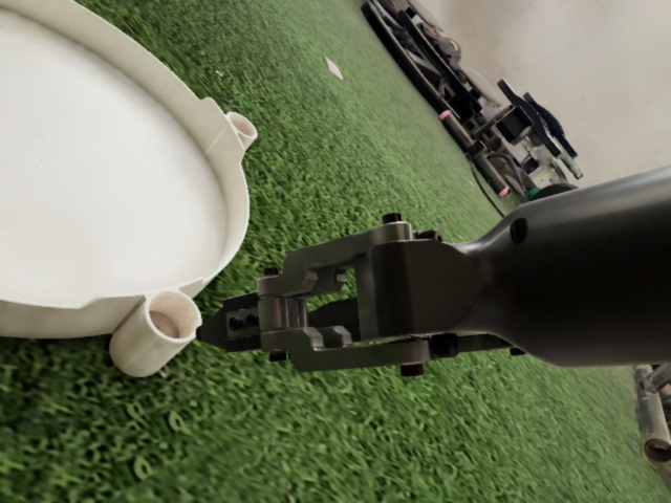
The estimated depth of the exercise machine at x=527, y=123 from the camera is 147 cm.
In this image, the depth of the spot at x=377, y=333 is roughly 12 cm.
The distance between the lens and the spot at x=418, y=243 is 12 cm.
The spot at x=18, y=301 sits 23 cm from the camera.
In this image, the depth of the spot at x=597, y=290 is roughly 11 cm.
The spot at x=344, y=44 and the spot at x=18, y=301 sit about 115 cm from each other.
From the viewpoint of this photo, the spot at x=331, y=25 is 124 cm away.
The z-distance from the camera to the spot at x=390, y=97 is 124 cm.
